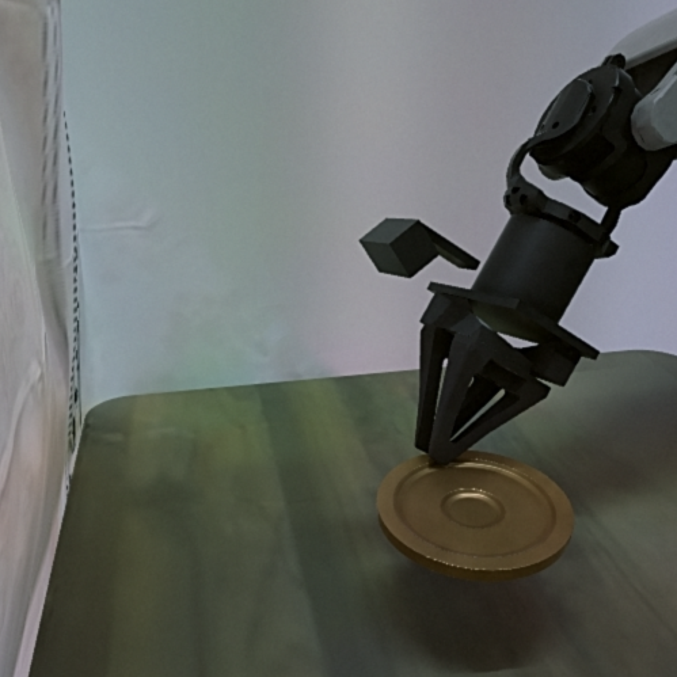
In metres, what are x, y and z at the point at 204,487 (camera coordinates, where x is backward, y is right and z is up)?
(-0.621, -0.107, -0.120)

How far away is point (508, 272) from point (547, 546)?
0.526 feet

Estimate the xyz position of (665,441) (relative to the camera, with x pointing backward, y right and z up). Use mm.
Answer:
(-686, 273, -88)

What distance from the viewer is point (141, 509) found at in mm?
592

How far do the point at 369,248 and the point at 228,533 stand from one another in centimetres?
23.4

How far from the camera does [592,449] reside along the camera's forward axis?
674mm

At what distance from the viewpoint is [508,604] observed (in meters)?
0.494

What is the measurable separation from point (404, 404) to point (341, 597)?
284 millimetres

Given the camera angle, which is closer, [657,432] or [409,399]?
[657,432]

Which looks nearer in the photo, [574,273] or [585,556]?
[574,273]

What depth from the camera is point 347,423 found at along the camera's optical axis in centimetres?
72.1

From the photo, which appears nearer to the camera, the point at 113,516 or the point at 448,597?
the point at 448,597

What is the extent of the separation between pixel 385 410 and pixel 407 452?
0.081 metres

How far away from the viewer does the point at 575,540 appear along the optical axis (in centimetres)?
55.6

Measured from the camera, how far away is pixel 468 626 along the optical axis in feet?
1.558

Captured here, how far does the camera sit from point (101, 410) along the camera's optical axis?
752mm

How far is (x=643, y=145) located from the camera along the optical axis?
47.7 centimetres
